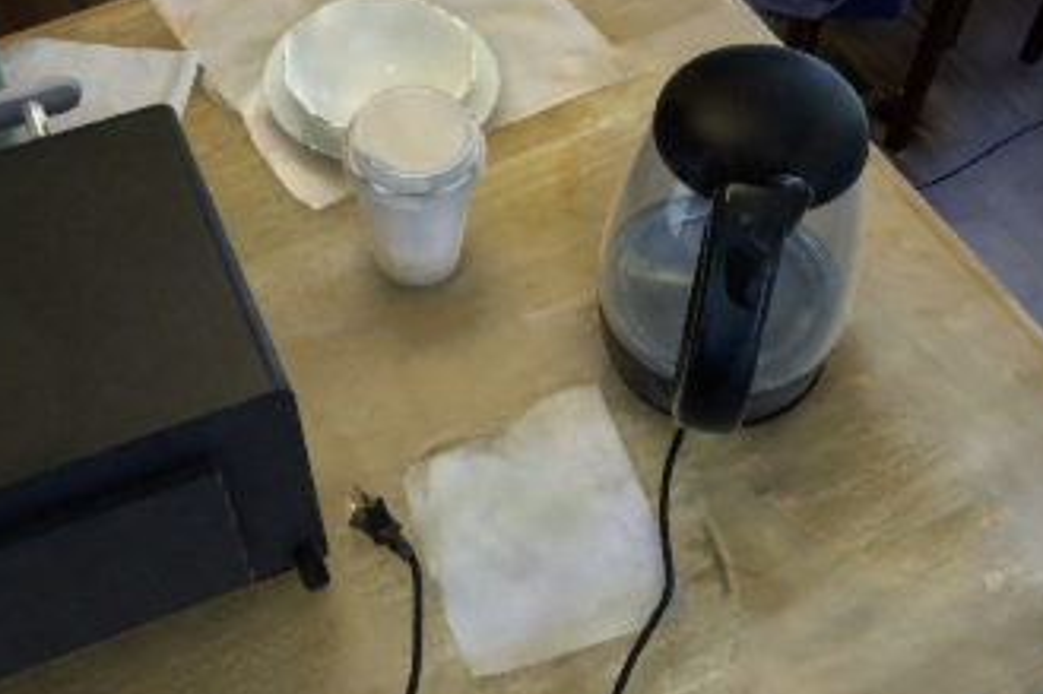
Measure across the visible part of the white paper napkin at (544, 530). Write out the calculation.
True size ≈ 14.0 cm
Endpoints: (430, 573), (643, 493)
Size in pixels = √((643 − 430)² + (573 − 493)²) = 228 px
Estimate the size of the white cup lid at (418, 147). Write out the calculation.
True size ≈ 8.8 cm
Endpoints: (342, 147), (485, 147)
Size in pixels = 485 − 342 = 143 px
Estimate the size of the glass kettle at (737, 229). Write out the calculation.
True size ≈ 21.3 cm
Endpoints: (687, 430), (783, 47)
Size in pixels = √((783 − 687)² + (430 − 47)²) = 395 px
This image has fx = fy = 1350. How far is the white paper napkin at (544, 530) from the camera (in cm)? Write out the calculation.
Distance = focal length × true size / size in pixels = 1350 × 14.0 / 228 = 82.9 cm
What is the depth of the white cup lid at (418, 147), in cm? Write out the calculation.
Distance = focal length × true size / size in pixels = 1350 × 8.8 / 143 = 83.1 cm
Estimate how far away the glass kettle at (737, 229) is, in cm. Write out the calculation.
Distance = focal length × true size / size in pixels = 1350 × 21.3 / 395 = 72.8 cm
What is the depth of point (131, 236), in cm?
67.9
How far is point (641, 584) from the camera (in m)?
0.80
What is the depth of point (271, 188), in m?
0.96
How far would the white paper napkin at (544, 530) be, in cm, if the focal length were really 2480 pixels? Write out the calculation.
Distance = focal length × true size / size in pixels = 2480 × 14.0 / 228 = 152.3 cm
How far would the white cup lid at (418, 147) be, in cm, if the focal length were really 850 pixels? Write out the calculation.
Distance = focal length × true size / size in pixels = 850 × 8.8 / 143 = 52.3 cm
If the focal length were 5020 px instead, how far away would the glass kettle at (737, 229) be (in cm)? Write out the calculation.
Distance = focal length × true size / size in pixels = 5020 × 21.3 / 395 = 270.7 cm
